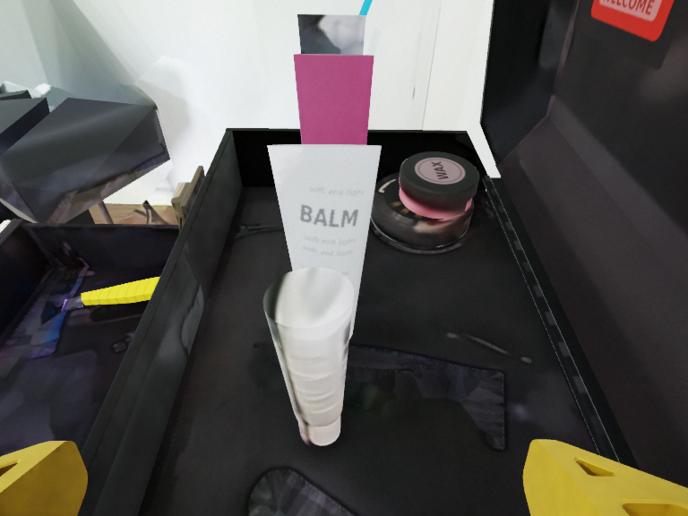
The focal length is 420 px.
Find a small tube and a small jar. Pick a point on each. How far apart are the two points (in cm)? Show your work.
Small tube: at (303, 307), depth: about 14.5 cm
Small jar: at (431, 183), depth: about 31.6 cm
Difference across the image: about 10.9 cm
Depth difference = 31.6 - 14.5 = 17.1 cm
Distance = sqrt(difference across the image^2 + depth difference^2) = sqrt(10.9^2 + 17.1^2) = 20.3 cm
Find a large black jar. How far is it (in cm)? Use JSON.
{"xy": [405, 226], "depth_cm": 32.1}
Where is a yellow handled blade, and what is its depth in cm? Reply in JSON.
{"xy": [133, 288], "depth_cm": 37.8}
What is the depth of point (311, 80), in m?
0.186
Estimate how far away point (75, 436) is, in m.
0.291
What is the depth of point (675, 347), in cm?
19.7
